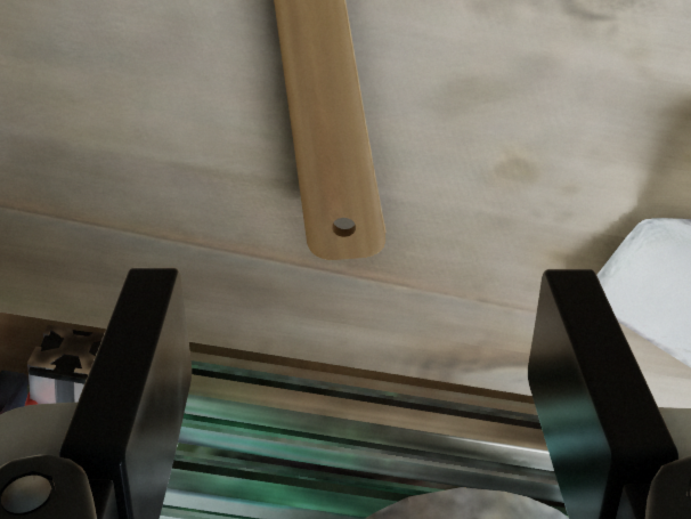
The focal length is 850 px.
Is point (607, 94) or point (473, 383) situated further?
point (473, 383)

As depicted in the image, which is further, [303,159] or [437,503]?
[437,503]

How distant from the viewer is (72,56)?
307 millimetres

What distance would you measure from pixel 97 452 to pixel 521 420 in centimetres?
41.5

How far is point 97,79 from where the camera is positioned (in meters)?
0.312

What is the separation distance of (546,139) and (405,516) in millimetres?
226

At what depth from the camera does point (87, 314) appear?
0.378 m

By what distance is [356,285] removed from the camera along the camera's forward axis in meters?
0.361

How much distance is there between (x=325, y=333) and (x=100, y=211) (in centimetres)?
11.0

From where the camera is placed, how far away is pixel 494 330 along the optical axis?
0.371 meters

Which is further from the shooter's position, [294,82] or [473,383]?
[473,383]

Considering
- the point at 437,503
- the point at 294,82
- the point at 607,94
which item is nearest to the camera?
the point at 294,82

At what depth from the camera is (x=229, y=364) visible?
0.472m

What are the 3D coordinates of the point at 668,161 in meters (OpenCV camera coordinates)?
(0.122, -0.037, 0.319)

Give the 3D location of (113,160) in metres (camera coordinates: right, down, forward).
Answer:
(-0.091, -0.039, 0.331)

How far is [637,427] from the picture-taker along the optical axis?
0.095 meters

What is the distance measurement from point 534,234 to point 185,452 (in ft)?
0.907

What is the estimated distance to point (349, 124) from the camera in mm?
290

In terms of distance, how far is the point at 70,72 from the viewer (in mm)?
310

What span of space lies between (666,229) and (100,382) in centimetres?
27.9

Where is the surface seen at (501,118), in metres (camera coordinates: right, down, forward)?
(0.058, -0.053, 0.312)

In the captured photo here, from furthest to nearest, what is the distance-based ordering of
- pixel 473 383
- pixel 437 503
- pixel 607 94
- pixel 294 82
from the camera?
pixel 437 503 > pixel 473 383 > pixel 607 94 > pixel 294 82

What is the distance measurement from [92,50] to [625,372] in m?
0.255
